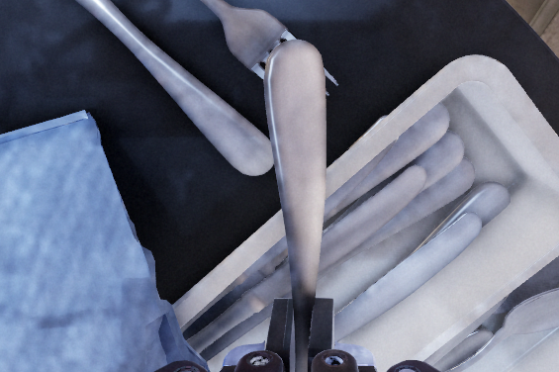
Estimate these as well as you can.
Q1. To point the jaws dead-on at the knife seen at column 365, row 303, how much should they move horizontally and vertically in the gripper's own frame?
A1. right by 2.8 centimeters, down by 3.0 centimeters

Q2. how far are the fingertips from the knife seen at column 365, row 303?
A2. 9.0 centimeters

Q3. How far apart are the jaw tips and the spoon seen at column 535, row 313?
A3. 16.9 centimeters

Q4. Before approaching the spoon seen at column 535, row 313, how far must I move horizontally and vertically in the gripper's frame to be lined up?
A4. right by 12.5 centimeters, down by 4.7 centimeters

